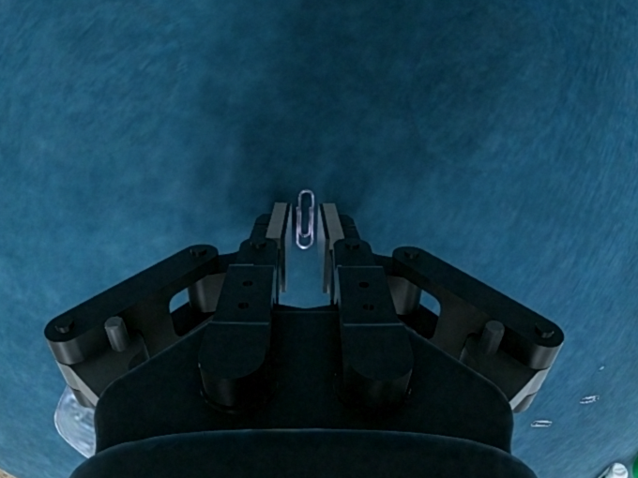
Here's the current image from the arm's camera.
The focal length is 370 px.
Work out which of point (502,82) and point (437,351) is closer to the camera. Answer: point (437,351)
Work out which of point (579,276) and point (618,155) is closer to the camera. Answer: point (618,155)
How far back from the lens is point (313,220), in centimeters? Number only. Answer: 16.9
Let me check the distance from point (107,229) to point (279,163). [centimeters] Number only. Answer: 9.5
